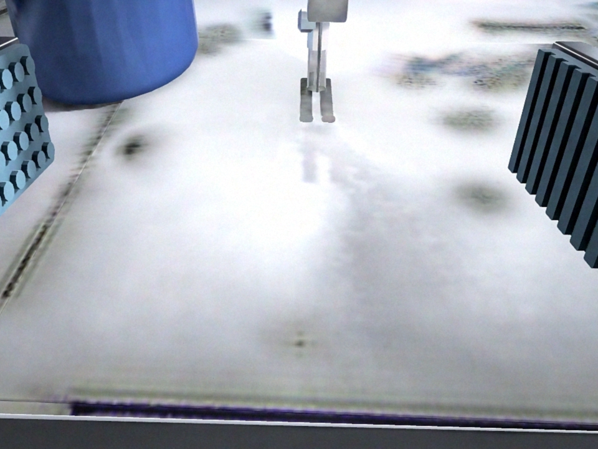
3D distance between point x=274, y=323 and point x=189, y=351 (meters)	0.019
direct distance point x=319, y=399–point x=173, y=366 (meters)	0.029
3D dist point x=389, y=177 to point x=370, y=192 (meters)	0.010
depth at point x=389, y=177 (meters)	0.151
sensor-to-point x=370, y=192 distance (meters)	0.145
